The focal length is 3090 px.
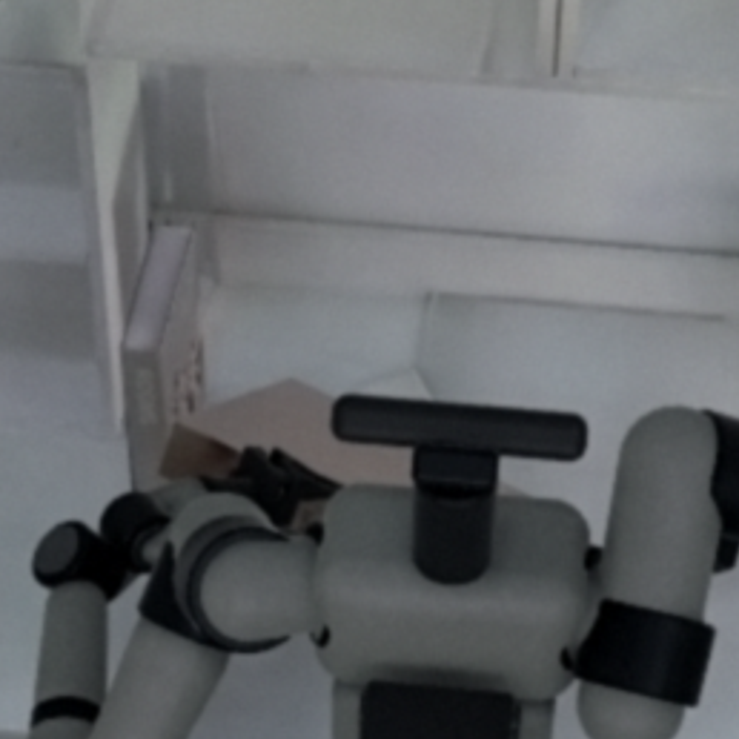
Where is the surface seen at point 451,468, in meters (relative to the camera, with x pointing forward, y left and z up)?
(2.145, -0.057, -0.068)

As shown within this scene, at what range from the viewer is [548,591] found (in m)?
2.233

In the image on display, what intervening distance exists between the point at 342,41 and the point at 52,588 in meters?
0.532

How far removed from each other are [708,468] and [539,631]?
170mm

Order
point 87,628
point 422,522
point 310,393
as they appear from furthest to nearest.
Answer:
point 310,393, point 87,628, point 422,522

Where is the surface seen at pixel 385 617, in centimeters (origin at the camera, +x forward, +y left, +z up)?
(224.9, -1.2, -18.0)

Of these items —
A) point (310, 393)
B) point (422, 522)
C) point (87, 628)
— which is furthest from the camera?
point (310, 393)

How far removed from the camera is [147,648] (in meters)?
2.383

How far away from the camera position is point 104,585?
262.9 centimetres

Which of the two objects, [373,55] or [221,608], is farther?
[373,55]

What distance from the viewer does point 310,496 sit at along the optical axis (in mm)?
2698

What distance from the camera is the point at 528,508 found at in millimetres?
2281

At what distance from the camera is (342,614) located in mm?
2254

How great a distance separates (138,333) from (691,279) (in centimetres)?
63.2

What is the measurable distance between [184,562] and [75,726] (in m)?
0.274

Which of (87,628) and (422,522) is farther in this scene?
(87,628)

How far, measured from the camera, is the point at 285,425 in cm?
285.9

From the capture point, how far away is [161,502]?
8.766 feet

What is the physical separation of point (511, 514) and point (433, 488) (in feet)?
0.393

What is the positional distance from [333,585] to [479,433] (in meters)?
0.179

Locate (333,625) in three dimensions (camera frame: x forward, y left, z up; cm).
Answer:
(226.9, 2.6, -18.8)

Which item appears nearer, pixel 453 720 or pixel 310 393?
pixel 453 720

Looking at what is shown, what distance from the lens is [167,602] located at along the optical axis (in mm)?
2376
